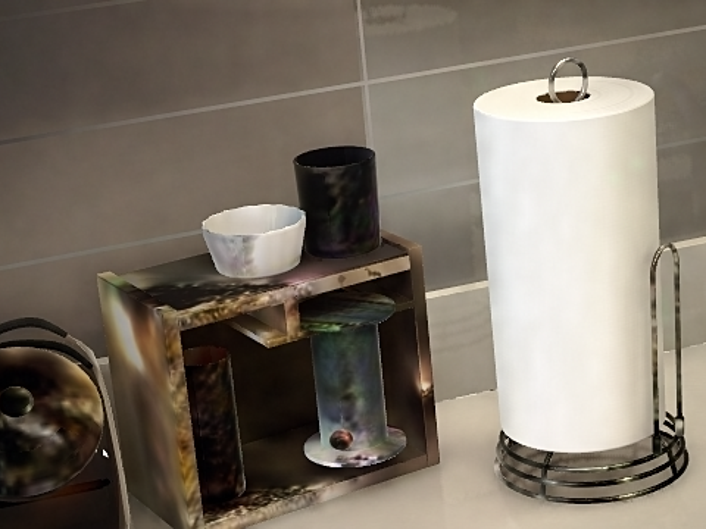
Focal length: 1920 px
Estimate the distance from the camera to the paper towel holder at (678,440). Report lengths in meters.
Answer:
1.65 m
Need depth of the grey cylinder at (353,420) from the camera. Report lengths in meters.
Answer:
1.59 m
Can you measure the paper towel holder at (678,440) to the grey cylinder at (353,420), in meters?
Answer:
0.29 m
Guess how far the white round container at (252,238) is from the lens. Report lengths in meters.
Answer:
1.55 m
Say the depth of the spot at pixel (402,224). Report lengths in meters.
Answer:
1.75 m
